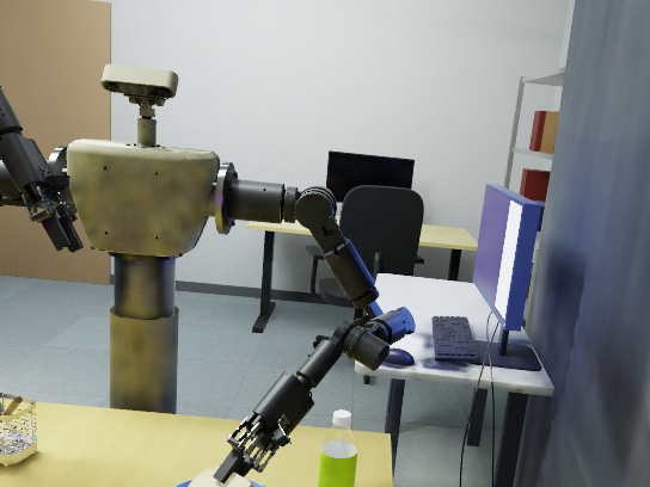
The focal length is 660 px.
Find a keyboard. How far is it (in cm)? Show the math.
Location: (448, 331)
Edges: (434, 339), (472, 339)
Span in the image = 472 - 434 = 38 px
Physical span ≈ 12.4 cm
Distance = focal length × physical span / span in the image = 660 × 12.4 / 38 = 215.4 cm
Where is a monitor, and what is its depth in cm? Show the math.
Location: (503, 247)
Edges: (506, 188), (507, 368)
Span in the image = √((507 - 506)² + (368 - 188)²) = 180 px
Physical span ≈ 53.9 cm
Distance = focal length × physical span / span in the image = 660 × 53.9 / 180 = 197.6 cm
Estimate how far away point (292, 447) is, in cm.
141.2
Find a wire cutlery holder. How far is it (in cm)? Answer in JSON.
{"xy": [11, 450], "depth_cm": 126.8}
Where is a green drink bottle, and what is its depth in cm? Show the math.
Location: (337, 451)
Edges: (317, 475), (354, 479)
Span in the image = √((354 - 317)² + (479 - 475)²) = 37 px
Physical span ≈ 6.3 cm
Distance = focal length × physical span / span in the image = 660 × 6.3 / 37 = 112.4 cm
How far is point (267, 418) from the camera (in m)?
1.14
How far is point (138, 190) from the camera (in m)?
1.41
